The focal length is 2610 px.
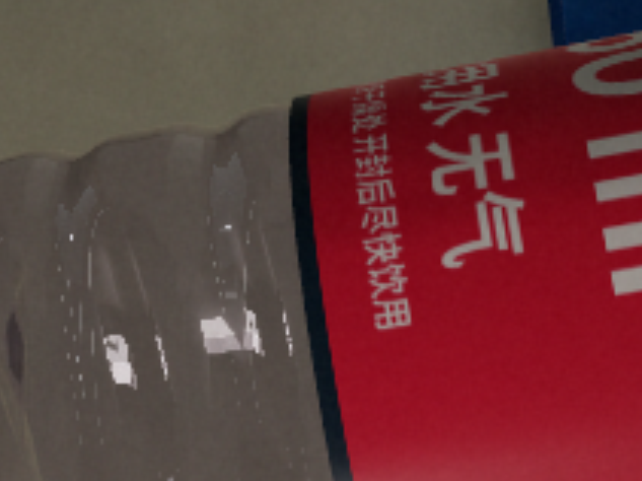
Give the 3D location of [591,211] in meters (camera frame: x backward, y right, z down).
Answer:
(-0.227, 0.023, -0.002)

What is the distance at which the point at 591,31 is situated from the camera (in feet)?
1.367

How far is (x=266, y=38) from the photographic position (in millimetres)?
448

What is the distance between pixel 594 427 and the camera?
224 millimetres

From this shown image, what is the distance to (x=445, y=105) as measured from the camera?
24.0cm

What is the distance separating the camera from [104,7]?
45.4cm

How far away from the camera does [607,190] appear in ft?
0.748

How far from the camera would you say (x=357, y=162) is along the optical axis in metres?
0.235

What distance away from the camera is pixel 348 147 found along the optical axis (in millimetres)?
237

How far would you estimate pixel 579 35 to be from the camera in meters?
0.416
